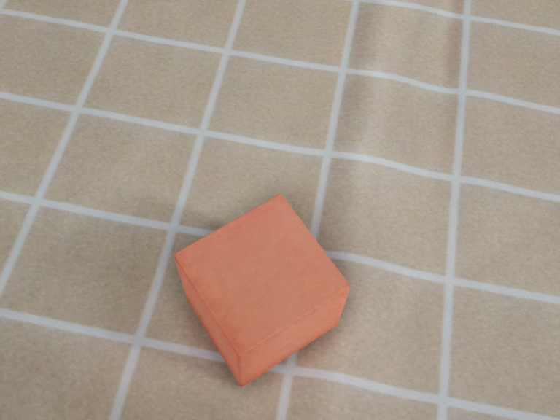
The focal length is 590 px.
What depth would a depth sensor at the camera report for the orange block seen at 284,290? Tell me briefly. 15.3 centimetres or so.
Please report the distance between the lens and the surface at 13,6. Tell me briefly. Estimated at 23.8 centimetres.
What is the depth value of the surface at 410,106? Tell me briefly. Roughly 22.4 centimetres from the viewpoint.
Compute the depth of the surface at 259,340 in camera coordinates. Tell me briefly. About 14.6 centimetres.
